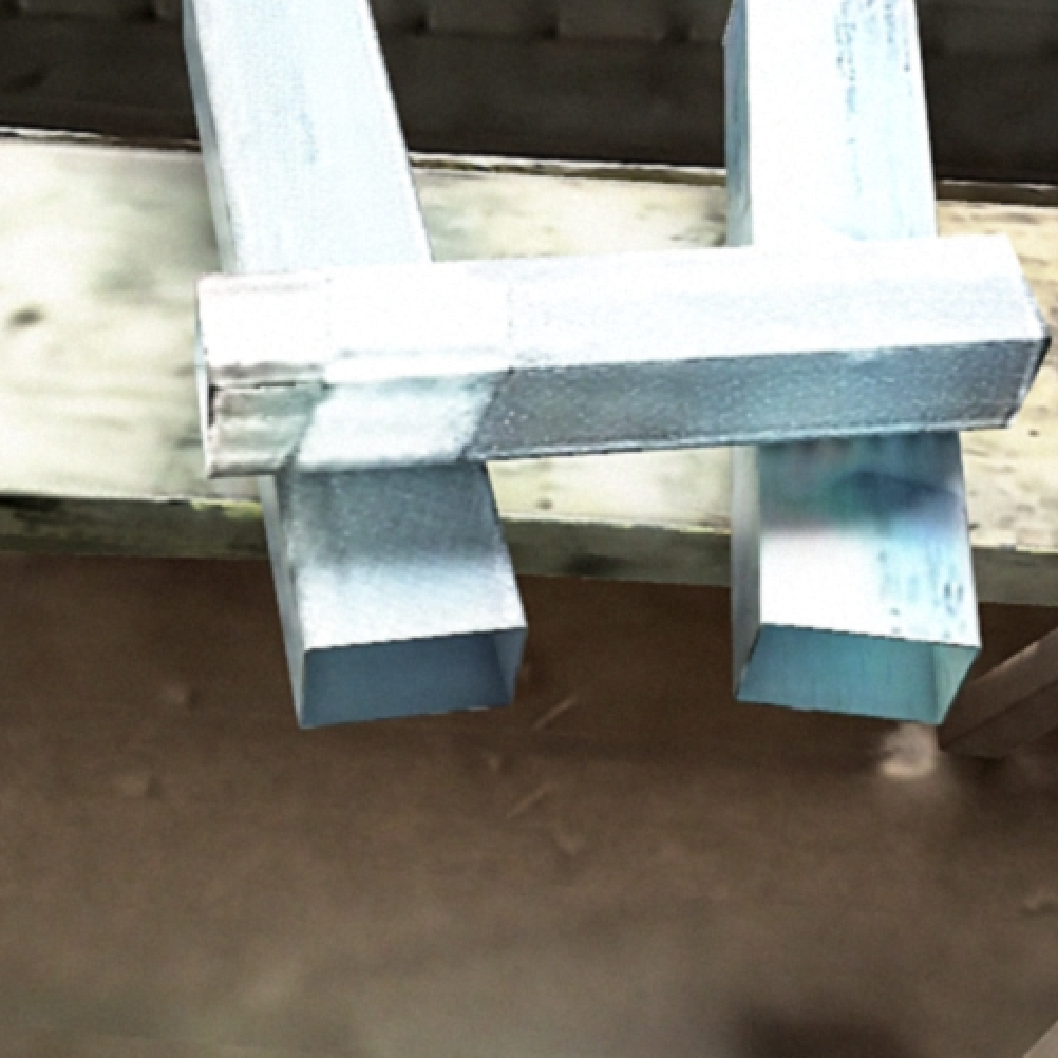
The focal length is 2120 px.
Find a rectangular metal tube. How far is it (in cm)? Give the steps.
Position in the image: (811, 569)
Edge pixels: (851, 439), (858, 715)
Size in pixels = √((858 − 851)² + (715 − 439)²) = 276 px
Physical size ≈ 9.9 cm
Distance = focal length × physical size / size in pixels = 2120 × 9.9 / 276 = 76.0 cm
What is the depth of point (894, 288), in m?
0.747
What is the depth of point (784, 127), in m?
0.870
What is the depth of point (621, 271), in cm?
74.3
